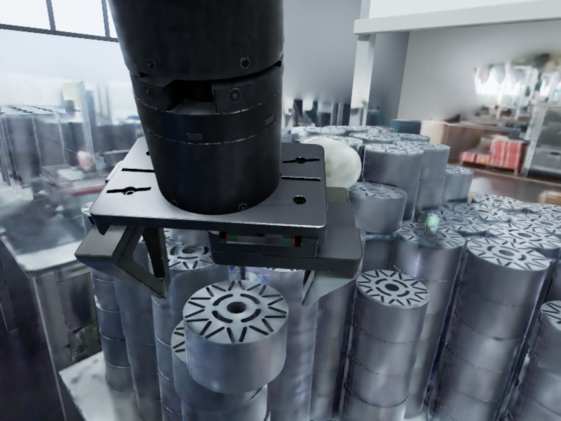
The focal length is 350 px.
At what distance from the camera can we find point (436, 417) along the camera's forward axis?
43.1 cm

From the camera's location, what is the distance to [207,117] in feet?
0.376

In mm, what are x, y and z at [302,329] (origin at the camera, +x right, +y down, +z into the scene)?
(21, 113, 331)

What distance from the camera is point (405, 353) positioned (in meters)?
0.352

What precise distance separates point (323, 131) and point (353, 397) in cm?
37.7

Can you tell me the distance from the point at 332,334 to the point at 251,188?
0.305m

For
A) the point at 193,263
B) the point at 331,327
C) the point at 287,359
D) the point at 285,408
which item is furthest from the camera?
the point at 331,327

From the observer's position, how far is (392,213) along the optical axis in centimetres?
39.0

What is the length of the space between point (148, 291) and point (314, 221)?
0.126m

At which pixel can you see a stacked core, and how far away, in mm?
(491, 389), 380 mm

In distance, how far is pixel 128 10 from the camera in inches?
3.84

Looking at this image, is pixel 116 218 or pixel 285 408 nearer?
pixel 116 218

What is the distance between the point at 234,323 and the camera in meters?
0.233

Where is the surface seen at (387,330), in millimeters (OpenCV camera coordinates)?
(106, 118, 344)

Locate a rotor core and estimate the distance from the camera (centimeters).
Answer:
(218, 351), 21.8 centimeters

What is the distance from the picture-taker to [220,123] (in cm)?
11.7

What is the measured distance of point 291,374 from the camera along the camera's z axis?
34.6 centimetres

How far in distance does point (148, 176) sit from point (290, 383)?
27.6 cm

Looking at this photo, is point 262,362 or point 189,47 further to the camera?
point 262,362
